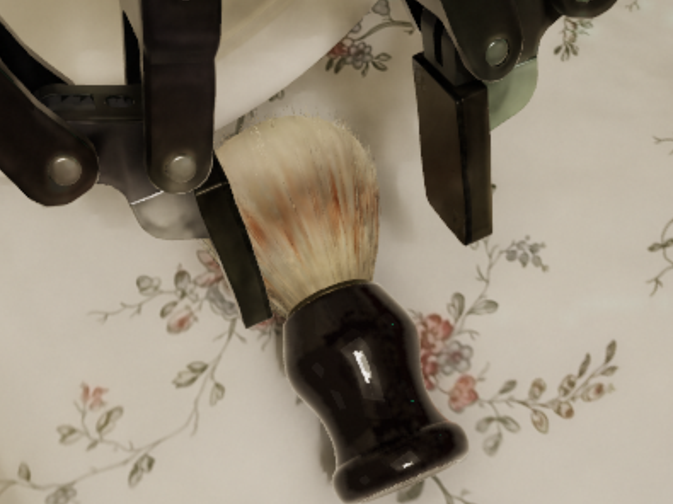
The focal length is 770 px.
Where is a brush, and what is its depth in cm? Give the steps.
Pixel: (329, 194)
Edge pixels: (278, 117), (404, 488)
Apparent size = sqrt((404 - 278)^2 + (488 - 117)^2) = 392 px
Real size ≈ 9.9 cm
Depth = focal length * real size / apparent size = 770 * 9.9 / 392 = 19.4 cm
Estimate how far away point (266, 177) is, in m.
0.197
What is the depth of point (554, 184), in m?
0.238
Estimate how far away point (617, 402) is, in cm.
21.9
